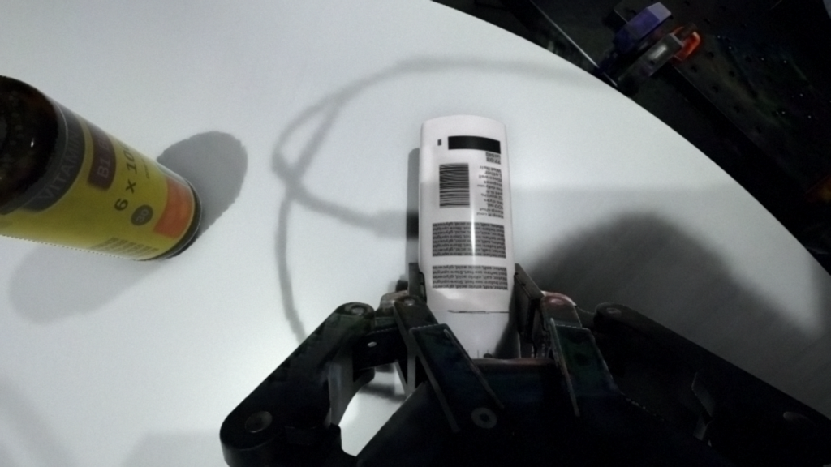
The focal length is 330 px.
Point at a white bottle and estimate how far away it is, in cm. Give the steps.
Location: (465, 230)
Edge pixels: (418, 214), (512, 212)
Apparent size = sqrt((512 - 418)^2 + (214 - 212)^2) = 94 px
Actual size: about 4.5 cm
Depth = focal length * actual size / apparent size = 330 * 4.5 / 94 = 15.8 cm
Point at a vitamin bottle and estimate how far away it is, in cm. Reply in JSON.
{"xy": [84, 194], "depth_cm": 11.4}
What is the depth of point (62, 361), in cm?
16.0
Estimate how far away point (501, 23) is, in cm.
147.2
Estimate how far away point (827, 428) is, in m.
0.073
